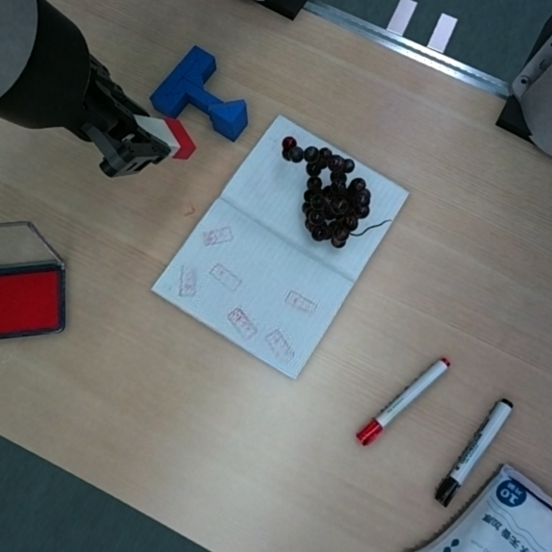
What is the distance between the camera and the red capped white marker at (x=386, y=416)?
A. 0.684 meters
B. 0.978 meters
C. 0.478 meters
C. 0.478 meters
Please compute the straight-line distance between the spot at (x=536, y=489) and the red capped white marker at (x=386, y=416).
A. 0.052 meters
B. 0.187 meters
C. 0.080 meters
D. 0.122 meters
B. 0.187 meters
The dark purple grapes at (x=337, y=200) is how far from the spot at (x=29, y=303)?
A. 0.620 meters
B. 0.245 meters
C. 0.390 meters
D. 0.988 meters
C. 0.390 meters
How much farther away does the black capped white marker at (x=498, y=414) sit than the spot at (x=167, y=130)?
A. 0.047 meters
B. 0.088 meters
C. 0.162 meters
B. 0.088 meters
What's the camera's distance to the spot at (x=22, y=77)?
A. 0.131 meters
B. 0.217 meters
B. 0.217 meters
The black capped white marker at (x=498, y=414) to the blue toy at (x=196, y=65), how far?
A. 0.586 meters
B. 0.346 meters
A. 0.586 meters
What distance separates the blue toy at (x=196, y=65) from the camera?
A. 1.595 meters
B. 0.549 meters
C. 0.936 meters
B. 0.549 meters
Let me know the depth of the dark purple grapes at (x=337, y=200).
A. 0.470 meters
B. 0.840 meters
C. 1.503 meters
A. 0.470 meters
